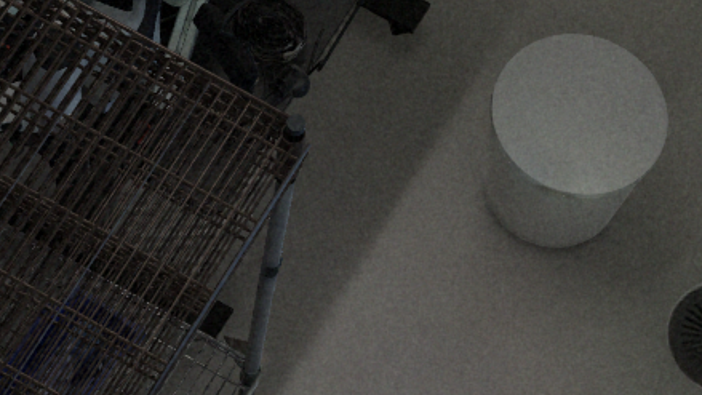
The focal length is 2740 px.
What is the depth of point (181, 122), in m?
3.646
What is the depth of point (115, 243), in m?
3.510
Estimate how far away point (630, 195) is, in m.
5.390
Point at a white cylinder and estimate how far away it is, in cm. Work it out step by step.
Location: (566, 120)
Endpoints: (497, 218), (629, 52)
Apparent size = √((629 - 497)² + (218 - 52)²) = 212 px
Actual size ≈ 42.4 cm
Depth = focal length · actual size / apparent size = 2740 · 42.4 / 212 = 548.0 cm
